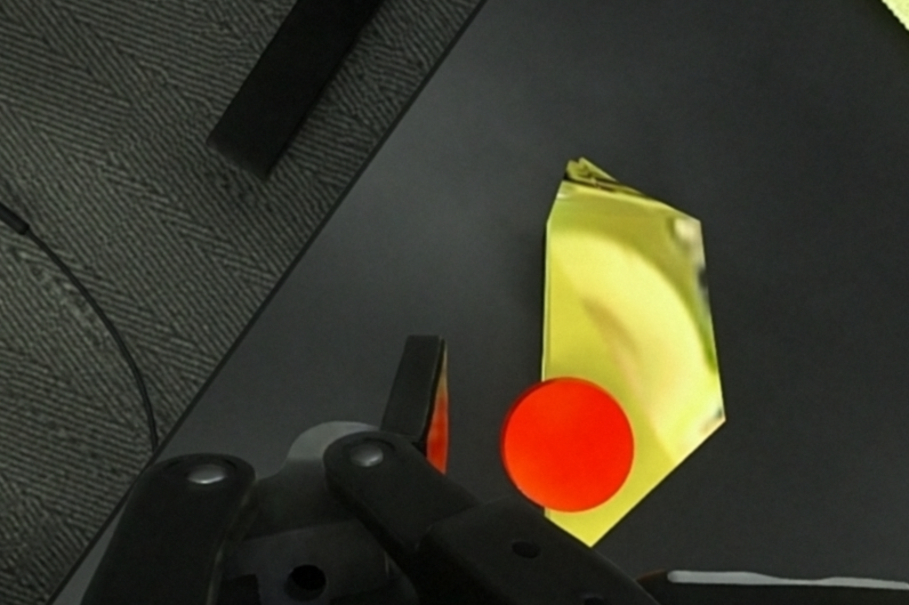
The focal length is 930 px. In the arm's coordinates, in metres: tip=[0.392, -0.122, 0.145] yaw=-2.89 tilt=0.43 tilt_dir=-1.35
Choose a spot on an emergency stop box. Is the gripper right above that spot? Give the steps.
Emergency stop box: at (643, 306)
Going straight down, the gripper lands at: (626, 350)
Gap right in the picture ≈ 0.004 m
Gap up in the picture ≈ 0.011 m
Picture right, in the arm's axes = (cos(yaw), sin(yaw)) = (cos(-2.89), sin(-2.89)) = (-0.969, -0.249)
Picture up, in the arm's axes = (-sin(yaw), cos(yaw)) = (0.249, -0.969)
Move = gap right × picture right + gap up × picture up = 0.004 × (-0.969, -0.249) + 0.011 × (0.249, -0.969) = (-0.001, -0.012) m
New position = tip + move = (0.392, -0.122) + (-0.001, -0.012) = (0.391, -0.134) m
Length of the move = √((-0.001)² + (-0.012)²) = 0.012 m
Lined up (within 0.02 m)? 0.012 < 0.02, so yes
